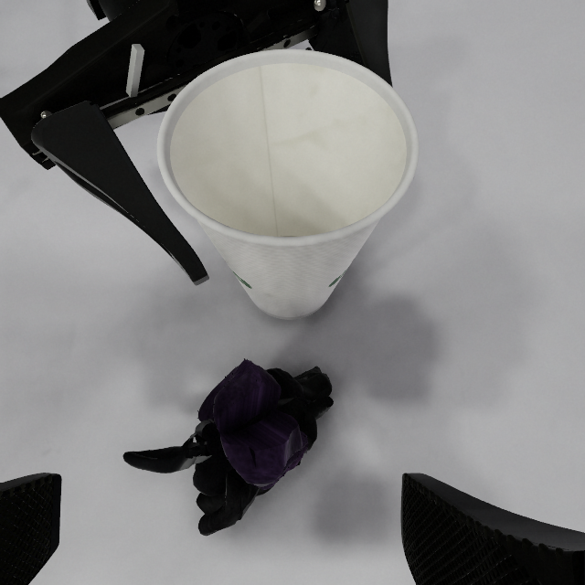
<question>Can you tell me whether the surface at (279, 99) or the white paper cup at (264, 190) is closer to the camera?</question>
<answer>the surface at (279, 99)</answer>
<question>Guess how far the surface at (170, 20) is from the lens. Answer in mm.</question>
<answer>131 mm</answer>
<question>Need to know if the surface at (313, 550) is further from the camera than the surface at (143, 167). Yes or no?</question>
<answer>no</answer>
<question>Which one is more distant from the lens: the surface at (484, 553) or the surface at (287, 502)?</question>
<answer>the surface at (287, 502)</answer>
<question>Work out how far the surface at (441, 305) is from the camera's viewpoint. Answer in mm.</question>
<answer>221 mm</answer>
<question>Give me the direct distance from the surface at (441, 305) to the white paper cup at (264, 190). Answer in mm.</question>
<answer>128 mm</answer>
